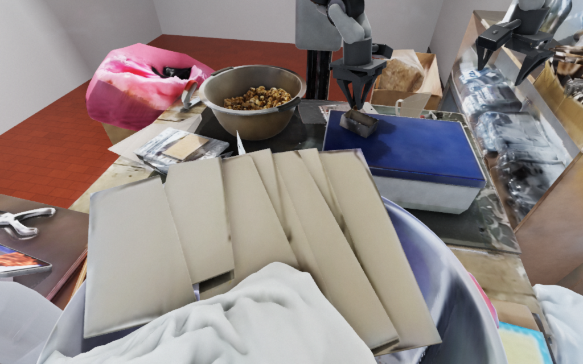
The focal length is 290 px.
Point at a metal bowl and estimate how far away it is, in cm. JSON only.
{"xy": [261, 76], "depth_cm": 95.2}
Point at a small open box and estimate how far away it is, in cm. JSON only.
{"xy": [346, 120], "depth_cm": 69.3}
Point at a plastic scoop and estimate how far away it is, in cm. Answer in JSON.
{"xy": [414, 102], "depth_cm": 85.0}
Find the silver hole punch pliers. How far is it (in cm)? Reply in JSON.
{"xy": [5, 220], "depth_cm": 54.3}
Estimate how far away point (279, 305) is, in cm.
25.5
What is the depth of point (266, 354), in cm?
21.4
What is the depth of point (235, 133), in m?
0.83
